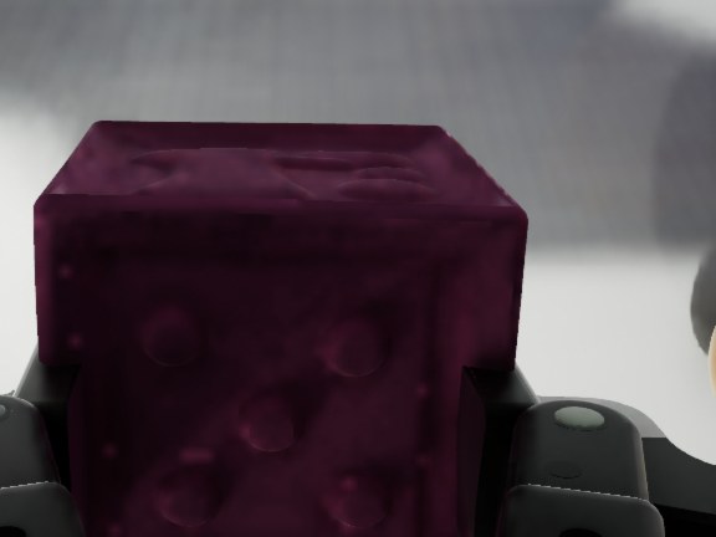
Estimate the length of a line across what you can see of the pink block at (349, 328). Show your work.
Real span ≈ 5.4 cm
Endpoints: (37, 328), (518, 328)
Apparent span = 518 - 37 = 481 px
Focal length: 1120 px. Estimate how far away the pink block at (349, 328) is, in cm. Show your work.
Distance from the camera = focal length × real span / apparent span = 1120 × 5.4 / 481 = 12.6 cm
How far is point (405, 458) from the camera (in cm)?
13.3
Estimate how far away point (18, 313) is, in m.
0.271
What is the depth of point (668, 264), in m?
0.271
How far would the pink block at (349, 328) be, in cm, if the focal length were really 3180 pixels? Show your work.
Distance from the camera = focal length × real span / apparent span = 3180 × 5.4 / 481 = 35.7 cm
